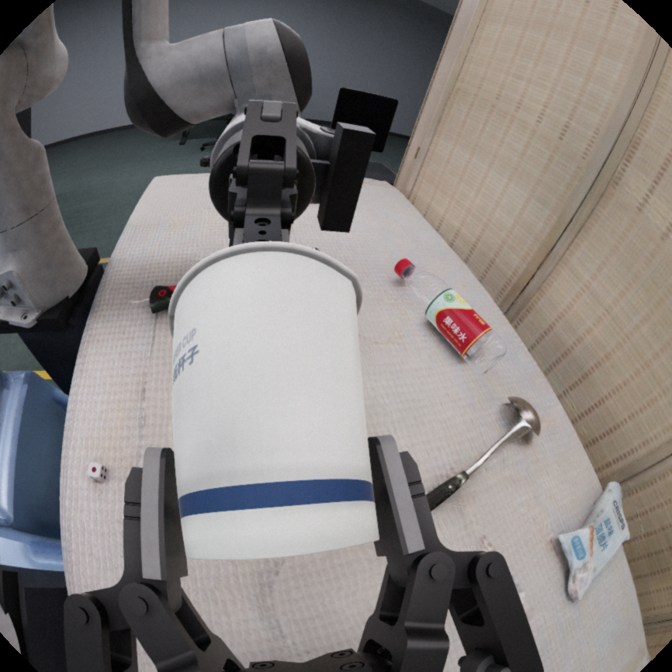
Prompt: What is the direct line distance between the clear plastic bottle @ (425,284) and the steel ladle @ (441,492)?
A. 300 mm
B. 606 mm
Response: A. 300 mm

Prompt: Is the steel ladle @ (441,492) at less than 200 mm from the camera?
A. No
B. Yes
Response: A. No

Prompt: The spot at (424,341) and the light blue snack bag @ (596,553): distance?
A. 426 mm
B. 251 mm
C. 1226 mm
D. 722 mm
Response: A. 426 mm

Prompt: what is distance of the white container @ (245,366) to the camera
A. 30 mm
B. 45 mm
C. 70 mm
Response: C. 70 mm

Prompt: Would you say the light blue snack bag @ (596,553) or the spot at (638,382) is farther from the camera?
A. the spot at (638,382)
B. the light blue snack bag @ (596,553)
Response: A. the spot at (638,382)

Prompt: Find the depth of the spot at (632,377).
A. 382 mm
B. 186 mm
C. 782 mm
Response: A. 382 mm

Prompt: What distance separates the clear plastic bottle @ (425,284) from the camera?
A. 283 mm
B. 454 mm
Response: B. 454 mm

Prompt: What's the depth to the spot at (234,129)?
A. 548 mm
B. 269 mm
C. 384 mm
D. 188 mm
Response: D. 188 mm

